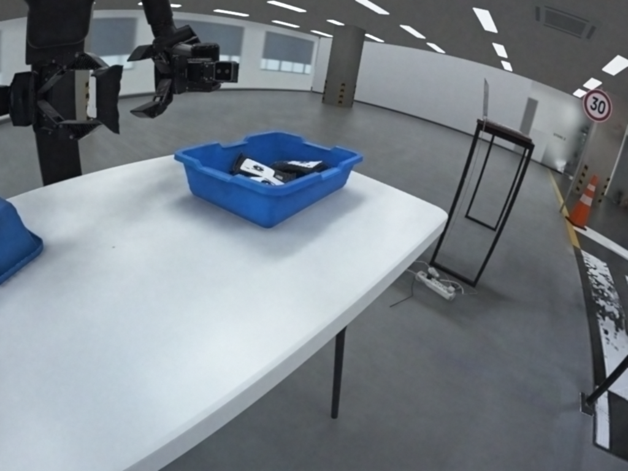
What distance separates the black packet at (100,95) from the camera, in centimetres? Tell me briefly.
Looks like 28.8 centimetres.

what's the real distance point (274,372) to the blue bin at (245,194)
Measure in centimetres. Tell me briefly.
My estimate is 26.2 centimetres.

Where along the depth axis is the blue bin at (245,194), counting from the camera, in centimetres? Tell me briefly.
Maybe 43.3 centimetres.

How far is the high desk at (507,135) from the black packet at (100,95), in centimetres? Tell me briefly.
About 168.9 centimetres.

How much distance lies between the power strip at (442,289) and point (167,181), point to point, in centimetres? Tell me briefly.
~151.3 centimetres

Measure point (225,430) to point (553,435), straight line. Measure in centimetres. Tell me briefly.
About 133.5 centimetres, straight-line.

